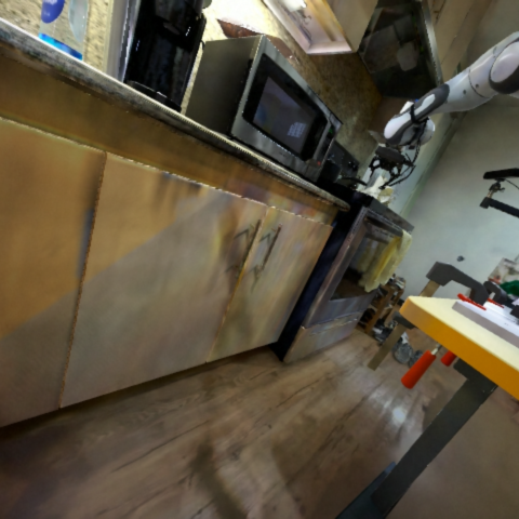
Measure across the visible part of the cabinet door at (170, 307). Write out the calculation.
True span ~ 43.1 cm
Endpoints: (82, 279), (220, 324)
Span in pixels = sqrt((220 - 82)**2 + (324 - 279)**2) = 145 px
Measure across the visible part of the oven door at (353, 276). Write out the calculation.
True span ~ 60.5 cm
Endpoints: (328, 321), (386, 219)
Span in pixels = sqrt((386 - 328)**2 + (321 - 219)**2) = 117 px
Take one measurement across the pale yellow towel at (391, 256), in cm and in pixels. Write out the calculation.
True span ~ 38.8 cm
Endpoints: (368, 291), (407, 232)
Span in pixels = sqrt((407 - 368)**2 + (291 - 232)**2) = 71 px
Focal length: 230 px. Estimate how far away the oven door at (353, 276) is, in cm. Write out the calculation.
Distance = focal length * true span / span in pixels = 230 * 60.5 / 117 = 118.9 cm
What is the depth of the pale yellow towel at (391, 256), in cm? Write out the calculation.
Distance = focal length * true span / span in pixels = 230 * 38.8 / 71 = 125.7 cm
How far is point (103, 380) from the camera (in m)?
0.63
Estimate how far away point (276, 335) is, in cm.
116.3
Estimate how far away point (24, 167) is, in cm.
35.6
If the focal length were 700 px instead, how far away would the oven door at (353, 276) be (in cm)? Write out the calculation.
Distance = focal length * true span / span in pixels = 700 * 60.5 / 117 = 362.0 cm
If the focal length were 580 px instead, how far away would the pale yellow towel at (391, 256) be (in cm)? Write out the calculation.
Distance = focal length * true span / span in pixels = 580 * 38.8 / 71 = 317.0 cm
